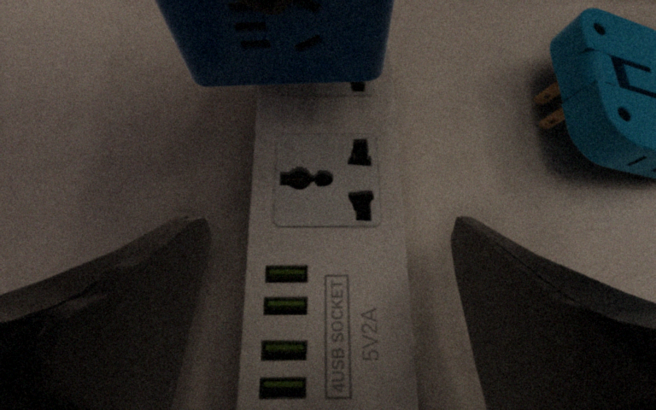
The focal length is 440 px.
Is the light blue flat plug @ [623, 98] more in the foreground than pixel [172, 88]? yes
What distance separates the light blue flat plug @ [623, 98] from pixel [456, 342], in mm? about 107 mm
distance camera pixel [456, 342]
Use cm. about 15.5 cm
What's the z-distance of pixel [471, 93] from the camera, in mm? about 197 mm
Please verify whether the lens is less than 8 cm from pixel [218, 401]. no
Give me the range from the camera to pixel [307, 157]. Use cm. about 14.7 cm
